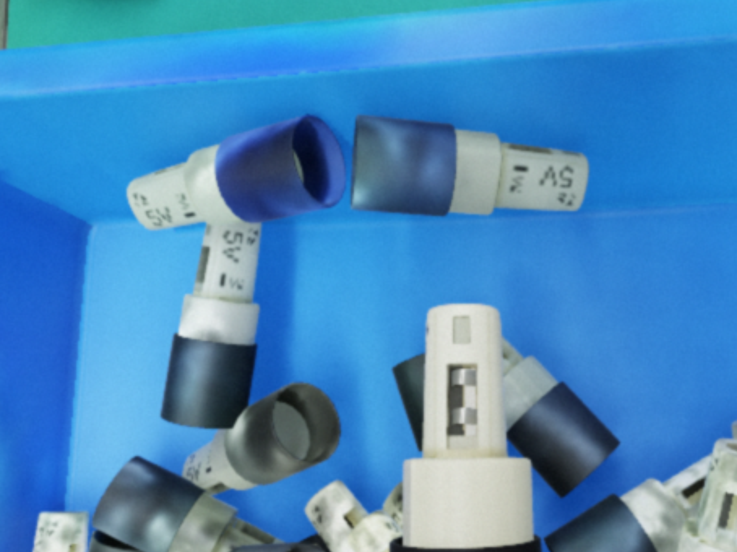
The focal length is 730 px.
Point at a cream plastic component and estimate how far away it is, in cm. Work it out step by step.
Pixel: (460, 437)
Endpoints: (468, 304), (468, 548)
Size in pixels = 548 - 304 = 244 px
Actual size ≈ 3.4 cm
Distance from the camera = focal length * actual size / size in pixels = 730 * 3.4 / 244 = 10.2 cm
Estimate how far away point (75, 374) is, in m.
0.238
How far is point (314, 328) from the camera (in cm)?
22.9
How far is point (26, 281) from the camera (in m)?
0.223
